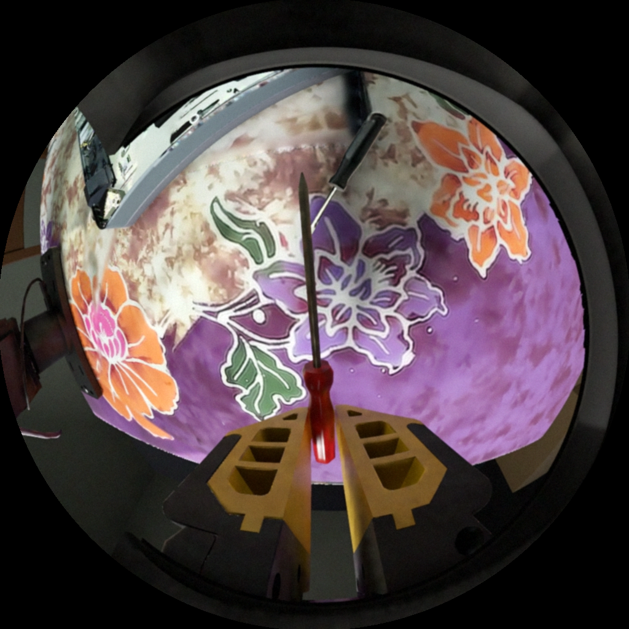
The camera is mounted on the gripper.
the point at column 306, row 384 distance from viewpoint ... 7.1 cm
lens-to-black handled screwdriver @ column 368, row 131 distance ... 7.6 cm
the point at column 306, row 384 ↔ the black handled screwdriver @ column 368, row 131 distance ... 11.4 cm
